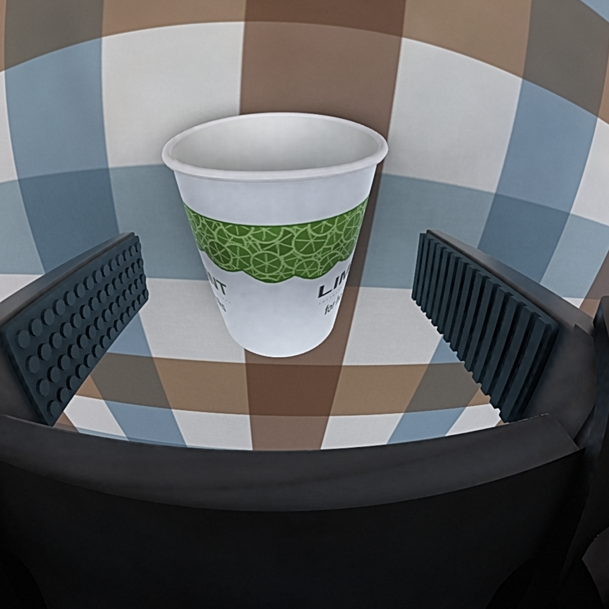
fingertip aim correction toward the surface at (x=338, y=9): 2.3 cm to the right, 9.7 cm up
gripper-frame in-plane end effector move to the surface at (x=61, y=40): 10.1 cm to the left, 10.3 cm up
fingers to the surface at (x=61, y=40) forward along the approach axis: 2.4 cm
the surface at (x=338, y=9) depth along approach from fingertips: 2.5 cm
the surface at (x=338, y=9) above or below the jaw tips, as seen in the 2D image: above
